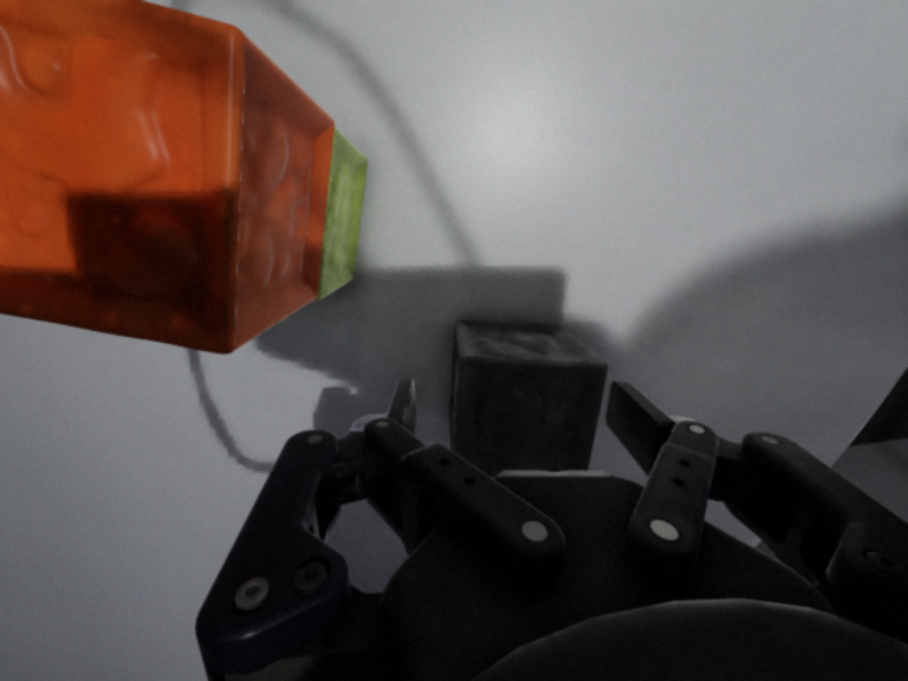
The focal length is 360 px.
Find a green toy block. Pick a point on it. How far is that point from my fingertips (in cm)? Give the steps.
Where the fingertips would meet: pixel (508, 387), depth: about 17.2 cm
Green toy block: pixel (344, 169), depth: about 13.3 cm
Ahead = object depth - fingertip depth = 13.3 - 17.2 = -3.9 cm
Right of the fingertips: about -6.5 cm
Down from the fingertips: about -8.4 cm
Distance = sqrt(ahead^2 + right^2 + down^2) = sqrt((-3.9)^2 + (-6.5)^2 + (-8.4)^2) = 11.3 cm
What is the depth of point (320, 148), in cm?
10.3
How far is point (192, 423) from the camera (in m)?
0.193
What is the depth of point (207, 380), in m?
0.186
